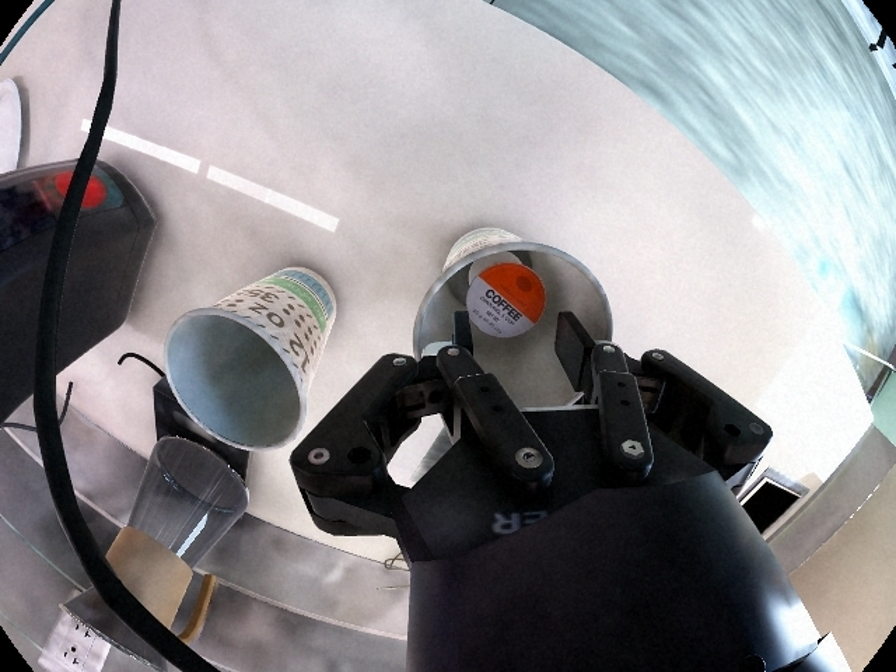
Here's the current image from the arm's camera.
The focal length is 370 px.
How far ahead along the tool axis is the coffee pod at pixel <499, 294> from the TCP?
Options: 9.6 centimetres | 5.6 centimetres | 3.2 centimetres
3.2 centimetres
is the gripper right of the patterned paper cup at pixel <224, 360>
Options: Yes | No
Yes
side-to-side offset of the surface at <633, 261> from fingertips
Options: left: 10.9 centimetres | right: 10.9 centimetres
right: 10.9 centimetres
Compute the x-y correction (tool frame, no approach) needed to point the gripper at the surface at <338, 98>.
Options: left: 10.3 centimetres; up: 12.4 centimetres | left: 10.3 centimetres; down: 12.4 centimetres | right: 10.3 centimetres; up: 12.4 centimetres | right: 10.3 centimetres; down: 12.4 centimetres
left: 10.3 centimetres; up: 12.4 centimetres
Am I, at my fingertips, closer than 50 centimetres to the surface at <791, 311>?
Options: Yes | No
Yes
Distance the end effector must still advance to come level with the patterned paper cup at pixel <224, 360>?
Options: 4.5 centimetres | 2.5 centimetres | 8.0 centimetres
2.5 centimetres
